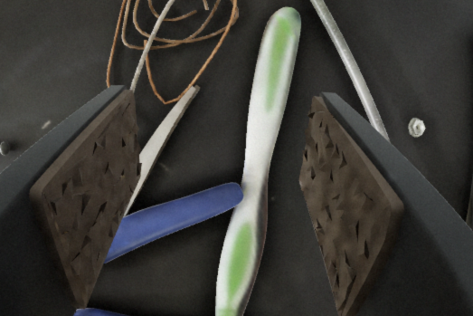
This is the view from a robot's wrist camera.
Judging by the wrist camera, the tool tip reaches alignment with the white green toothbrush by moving down.
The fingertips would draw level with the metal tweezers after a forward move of 0.05 m.
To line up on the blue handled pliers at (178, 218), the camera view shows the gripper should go down.
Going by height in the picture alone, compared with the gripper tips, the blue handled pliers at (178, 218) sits lower.
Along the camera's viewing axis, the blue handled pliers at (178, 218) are 0.13 m out.
